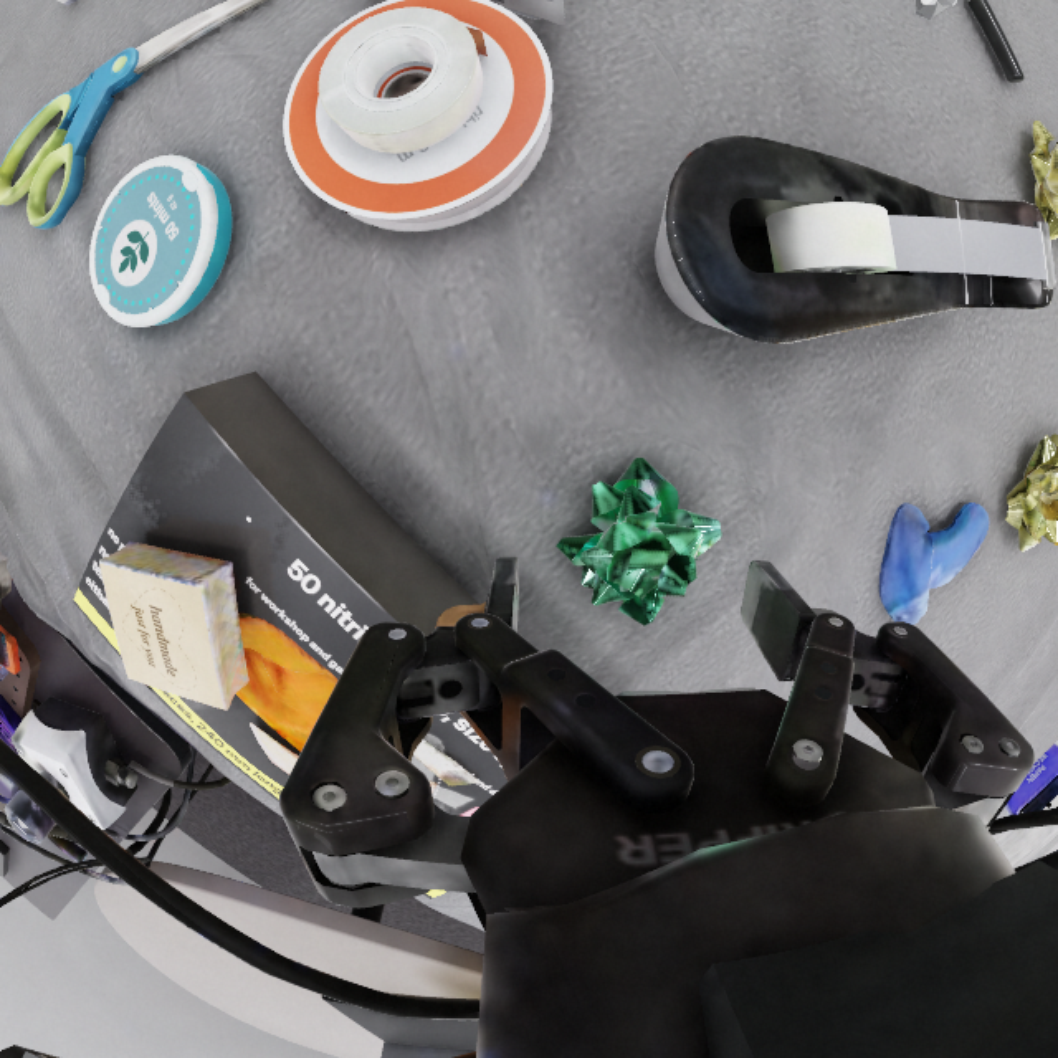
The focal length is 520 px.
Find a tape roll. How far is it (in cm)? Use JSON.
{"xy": [352, 73], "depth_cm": 11.7}
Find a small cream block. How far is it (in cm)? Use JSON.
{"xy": [184, 617], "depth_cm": 14.4}
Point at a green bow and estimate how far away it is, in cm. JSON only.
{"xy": [633, 514], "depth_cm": 18.8}
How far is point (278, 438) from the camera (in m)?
0.180
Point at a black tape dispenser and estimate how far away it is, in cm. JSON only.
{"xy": [693, 240], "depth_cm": 11.7}
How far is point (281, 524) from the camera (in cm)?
15.8
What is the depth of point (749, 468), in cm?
20.5
